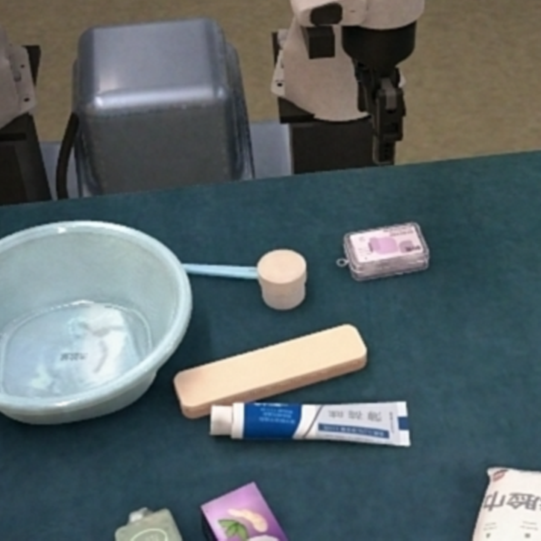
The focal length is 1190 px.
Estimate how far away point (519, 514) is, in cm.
110.7
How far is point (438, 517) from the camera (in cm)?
114.8
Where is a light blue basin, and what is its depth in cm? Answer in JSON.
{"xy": [96, 315], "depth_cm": 132.3}
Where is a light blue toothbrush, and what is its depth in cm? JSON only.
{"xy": [191, 268], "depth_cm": 137.7}
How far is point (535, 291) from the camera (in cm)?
137.7
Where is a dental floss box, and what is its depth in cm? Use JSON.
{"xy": [384, 243], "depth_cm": 139.3}
